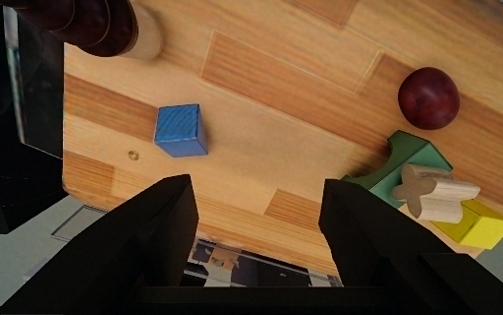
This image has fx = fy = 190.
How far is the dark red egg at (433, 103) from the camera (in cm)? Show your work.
Actual span: about 4.2 cm
Edge pixels: (407, 76), (451, 121)
Span in the image = sqrt((451 - 407)^2 + (121 - 76)^2) = 63 px
Depth = focal length * actual span / span in the image = 190 * 4.2 / 63 = 12.7 cm
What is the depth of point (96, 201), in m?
0.168
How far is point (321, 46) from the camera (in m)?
0.122
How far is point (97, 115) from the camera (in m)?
0.139
